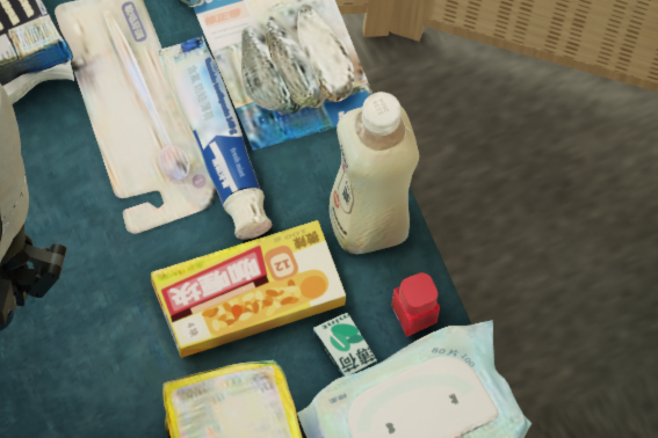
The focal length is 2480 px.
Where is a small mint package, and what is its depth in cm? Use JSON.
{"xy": [337, 342], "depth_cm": 209.5}
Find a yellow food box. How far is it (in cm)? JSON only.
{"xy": [259, 274], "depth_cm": 211.6}
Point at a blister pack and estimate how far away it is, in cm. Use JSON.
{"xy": [281, 93], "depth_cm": 217.7}
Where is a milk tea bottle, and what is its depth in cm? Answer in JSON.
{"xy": [373, 199], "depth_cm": 205.9}
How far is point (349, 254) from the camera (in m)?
2.149
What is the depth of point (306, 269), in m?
2.119
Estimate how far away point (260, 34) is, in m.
2.219
